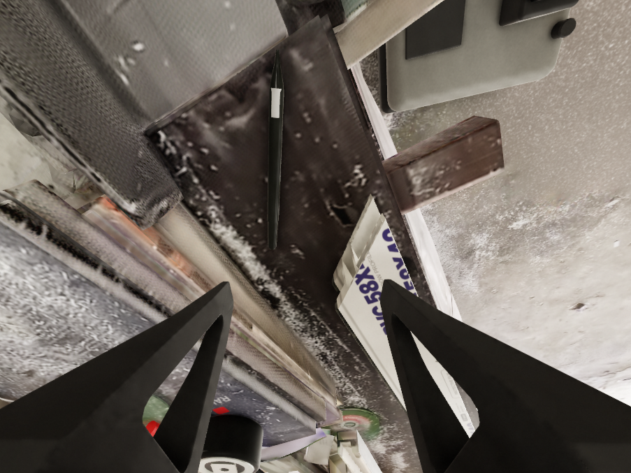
Prompt: Where do I need to move, side to side and up and down, to be pointing at the dark brown block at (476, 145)? Reply in plain English.
Response: Needs 12.2 centimeters to the right and 4.6 centimeters up to point at the dark brown block.

Prompt: Pixel (372, 437) is the target. How far do I shift sideways and vertically to align? Reply in plain English.
Response: I'd say 11.0 centimeters to the right and 38.6 centimeters down.

Prompt: Work out how far left or right the black pen at (272, 191) is from the claw. Reply in plain English.
Response: Approximately 2.3 centimeters to the left.

Prompt: Please report the left/right offset of pixel (122, 7) from the gripper. Reply in plain English.
Response: That's 9.9 centimeters to the left.

Prompt: How far should I advance the hand so its fingertips are level with the dark brown block? Reply in plain English.
Response: About 10.2 centimeters.

